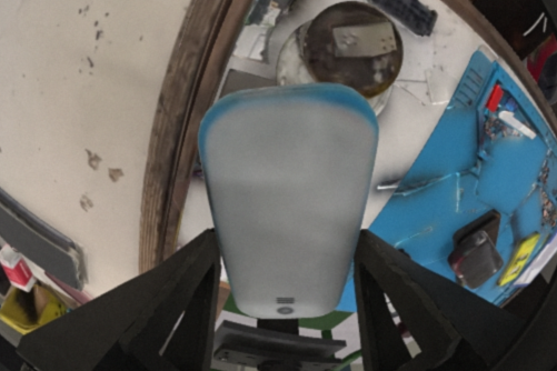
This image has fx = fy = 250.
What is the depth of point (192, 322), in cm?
7.2
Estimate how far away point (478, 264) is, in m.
0.217
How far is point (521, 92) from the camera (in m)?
0.145
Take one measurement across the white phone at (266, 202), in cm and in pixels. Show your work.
Real span ≈ 5.2 cm
Opposite edges: (210, 206), (367, 196)
Span in pixels = √((367 − 210)² + (206 − 196)²) = 157 px
